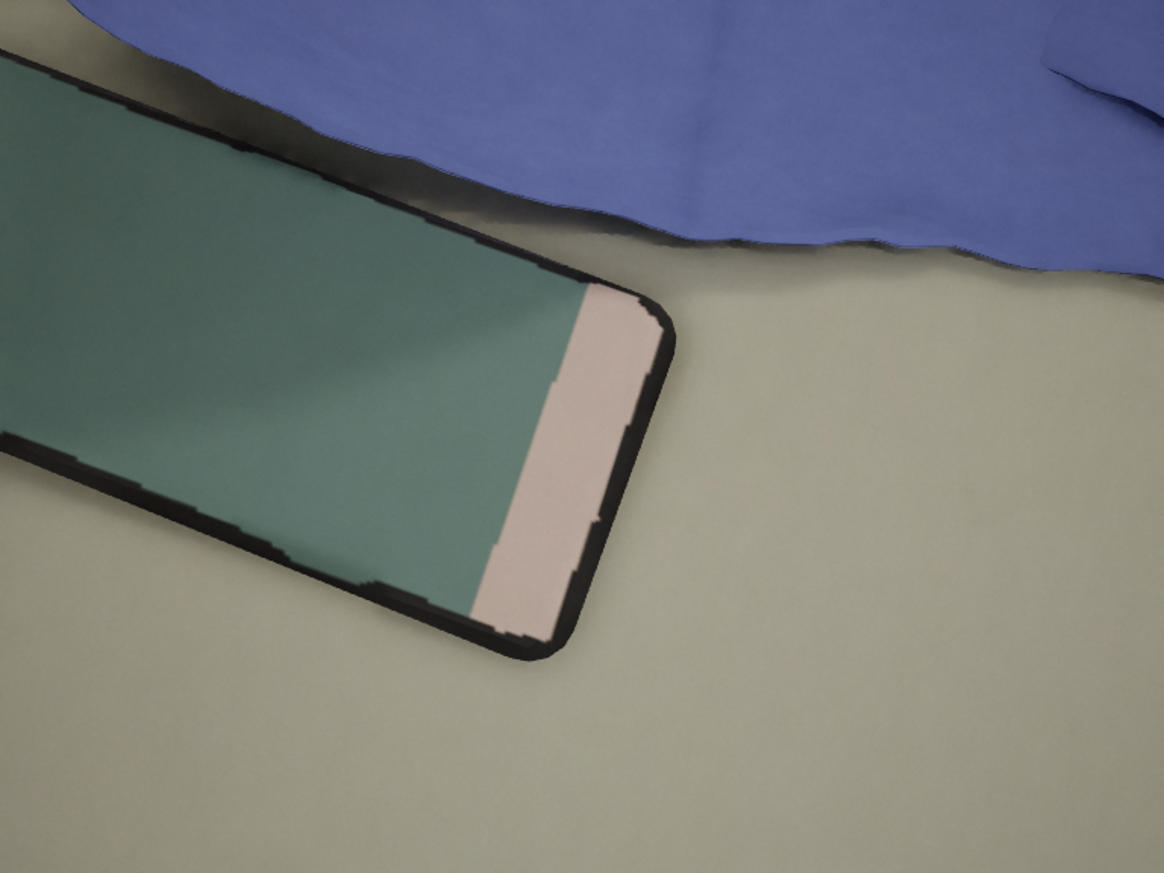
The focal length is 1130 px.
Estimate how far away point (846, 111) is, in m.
0.233
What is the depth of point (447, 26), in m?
0.199
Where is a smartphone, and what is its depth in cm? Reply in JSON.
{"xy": [403, 370], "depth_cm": 21.7}
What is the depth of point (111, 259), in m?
0.220
